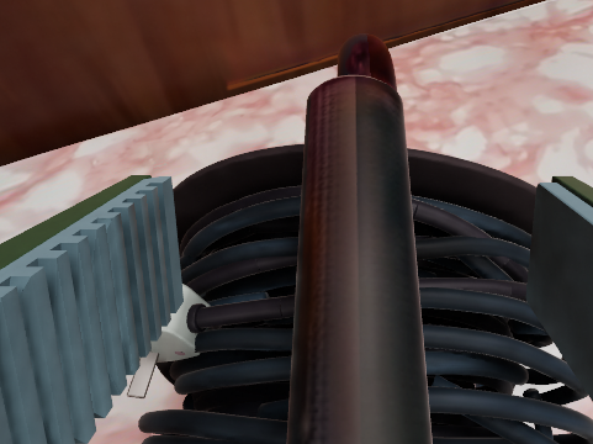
Sideways, where's the black cable located at 202,313 compared to the fingertips? (in m)
=> 0.055 m to the left.
vertical gripper-frame offset to the black cable located at 202,313? (in m)
=> 0.061 m down.
The spot at 274,265 - right of the hand or not?
=> No.
